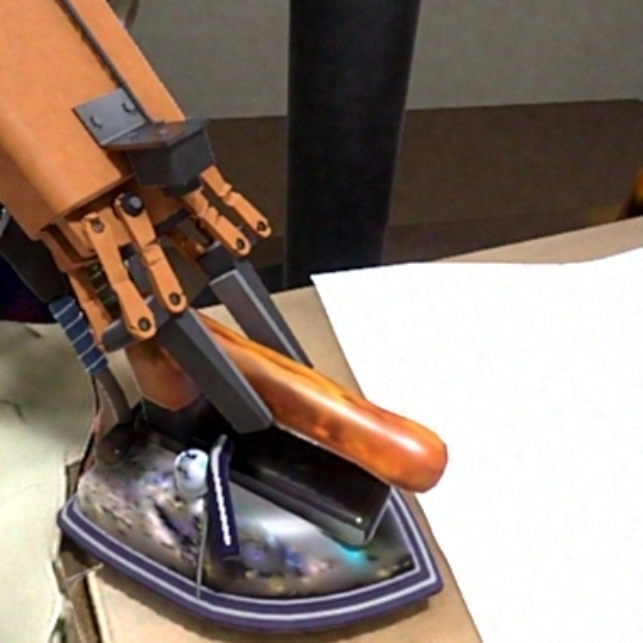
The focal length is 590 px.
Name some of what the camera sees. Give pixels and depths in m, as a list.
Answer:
- steam iron [196, 497]: 0.310 m

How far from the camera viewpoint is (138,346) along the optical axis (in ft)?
0.959

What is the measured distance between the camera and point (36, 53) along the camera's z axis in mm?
224

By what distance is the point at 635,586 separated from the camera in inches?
13.88

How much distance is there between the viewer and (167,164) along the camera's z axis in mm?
223

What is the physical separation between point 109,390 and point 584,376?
37.2 cm

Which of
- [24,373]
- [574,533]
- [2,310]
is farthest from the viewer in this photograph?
[2,310]

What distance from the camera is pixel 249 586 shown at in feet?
0.980

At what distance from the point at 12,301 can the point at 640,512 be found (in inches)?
23.62

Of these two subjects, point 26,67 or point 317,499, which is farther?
point 317,499

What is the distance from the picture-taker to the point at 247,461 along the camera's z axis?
314 millimetres

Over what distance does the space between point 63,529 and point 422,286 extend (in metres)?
0.376

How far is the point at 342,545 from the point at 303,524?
0.023 m

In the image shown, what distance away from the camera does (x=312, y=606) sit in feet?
0.998

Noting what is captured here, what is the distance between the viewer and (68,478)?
0.361m

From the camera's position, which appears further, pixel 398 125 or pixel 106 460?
pixel 398 125

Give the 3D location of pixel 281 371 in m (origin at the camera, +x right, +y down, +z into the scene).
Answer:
(-0.019, 0.023, 0.276)

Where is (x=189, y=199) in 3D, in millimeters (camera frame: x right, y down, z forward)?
(-59, -54, 265)
